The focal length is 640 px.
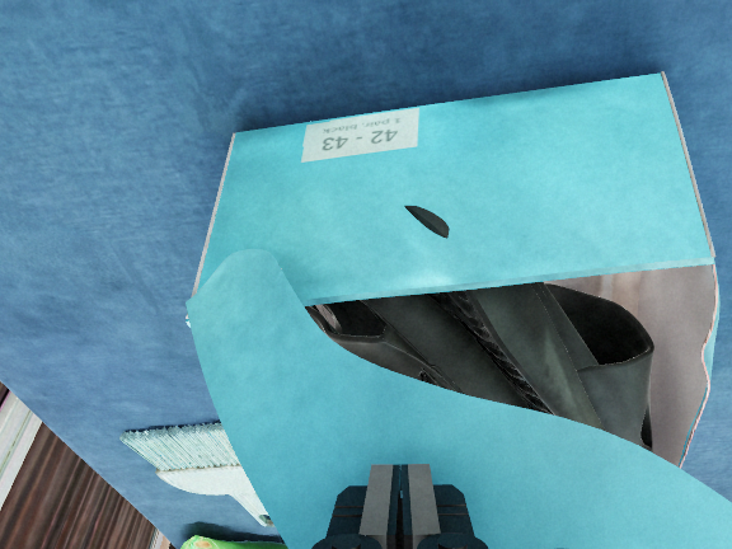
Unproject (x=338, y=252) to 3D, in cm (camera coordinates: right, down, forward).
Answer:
(-1.0, -0.9, 24.9)

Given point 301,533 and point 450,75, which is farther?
point 450,75

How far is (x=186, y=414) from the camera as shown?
0.51m

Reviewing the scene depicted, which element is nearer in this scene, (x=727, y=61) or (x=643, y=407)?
(x=727, y=61)

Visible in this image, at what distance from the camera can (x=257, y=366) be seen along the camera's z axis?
209 mm

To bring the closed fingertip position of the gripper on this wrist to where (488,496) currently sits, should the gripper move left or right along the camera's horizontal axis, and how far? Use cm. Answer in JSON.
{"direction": "right", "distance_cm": 2.1}

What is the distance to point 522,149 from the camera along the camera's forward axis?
0.846 ft

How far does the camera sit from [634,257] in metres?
0.21

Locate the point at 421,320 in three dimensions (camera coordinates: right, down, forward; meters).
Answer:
(0.023, 0.019, 0.266)

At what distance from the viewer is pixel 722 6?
0.25 m

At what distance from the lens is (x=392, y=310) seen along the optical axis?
0.26m

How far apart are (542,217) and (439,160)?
5.3 centimetres

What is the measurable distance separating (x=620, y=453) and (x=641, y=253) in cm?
8.8

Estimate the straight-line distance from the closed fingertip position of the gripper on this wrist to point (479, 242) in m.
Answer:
0.12

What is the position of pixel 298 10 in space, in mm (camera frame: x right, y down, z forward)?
(-28, -108, 264)

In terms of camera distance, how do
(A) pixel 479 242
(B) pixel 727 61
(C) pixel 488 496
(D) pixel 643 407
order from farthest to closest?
1. (D) pixel 643 407
2. (B) pixel 727 61
3. (A) pixel 479 242
4. (C) pixel 488 496

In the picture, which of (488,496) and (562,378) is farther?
(562,378)

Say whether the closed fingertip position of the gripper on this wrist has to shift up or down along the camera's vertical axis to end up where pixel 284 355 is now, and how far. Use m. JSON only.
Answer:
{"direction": "up", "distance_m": 0.029}

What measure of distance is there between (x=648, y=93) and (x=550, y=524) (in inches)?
7.45

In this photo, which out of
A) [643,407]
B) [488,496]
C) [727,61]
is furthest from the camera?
[643,407]

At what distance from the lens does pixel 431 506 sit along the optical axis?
12.5cm

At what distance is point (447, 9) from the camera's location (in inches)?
10.17

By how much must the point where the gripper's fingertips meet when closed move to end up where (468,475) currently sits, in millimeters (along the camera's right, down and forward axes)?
(17, -5, 12)

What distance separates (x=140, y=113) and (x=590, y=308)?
0.833 ft

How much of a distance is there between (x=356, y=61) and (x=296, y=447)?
0.17 meters

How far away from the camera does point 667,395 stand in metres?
0.33

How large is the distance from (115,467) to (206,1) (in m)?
0.45
